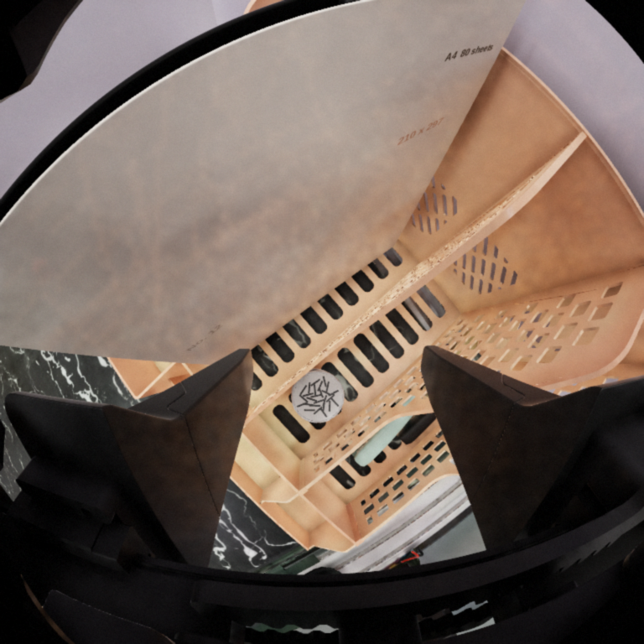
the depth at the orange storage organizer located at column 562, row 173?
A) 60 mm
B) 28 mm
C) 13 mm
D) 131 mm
D
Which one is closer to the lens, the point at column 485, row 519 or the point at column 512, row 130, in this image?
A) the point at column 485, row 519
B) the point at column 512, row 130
A
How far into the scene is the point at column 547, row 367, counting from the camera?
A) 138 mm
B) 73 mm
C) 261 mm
A
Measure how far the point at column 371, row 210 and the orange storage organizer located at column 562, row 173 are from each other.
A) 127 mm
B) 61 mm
A
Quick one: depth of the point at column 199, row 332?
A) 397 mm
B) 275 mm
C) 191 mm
C
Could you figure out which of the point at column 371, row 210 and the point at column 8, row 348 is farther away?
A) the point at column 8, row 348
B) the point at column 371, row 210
A
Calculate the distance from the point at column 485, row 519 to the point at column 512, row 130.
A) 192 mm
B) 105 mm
A
